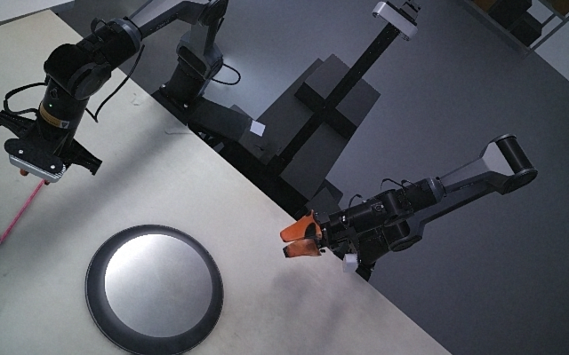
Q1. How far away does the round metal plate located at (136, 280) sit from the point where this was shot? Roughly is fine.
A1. From where the picture was taken, the round metal plate located at (136, 280) is about 0.86 m away.

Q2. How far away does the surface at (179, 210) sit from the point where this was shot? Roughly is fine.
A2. From where the picture was taken, the surface at (179, 210) is about 1.01 m away.

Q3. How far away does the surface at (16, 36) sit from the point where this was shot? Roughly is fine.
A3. From where the picture was taken, the surface at (16, 36) is about 1.05 m away.

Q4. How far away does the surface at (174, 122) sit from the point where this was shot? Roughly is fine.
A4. From where the picture was taken, the surface at (174, 122) is about 1.14 m away.

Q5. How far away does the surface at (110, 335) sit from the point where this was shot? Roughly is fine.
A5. From where the picture was taken, the surface at (110, 335) is about 0.80 m away.

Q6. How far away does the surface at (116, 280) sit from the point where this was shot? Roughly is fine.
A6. From where the picture was taken, the surface at (116, 280) is about 0.84 m away.

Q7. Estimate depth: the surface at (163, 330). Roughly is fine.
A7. The range from the camera to the surface at (163, 330) is 0.83 m.

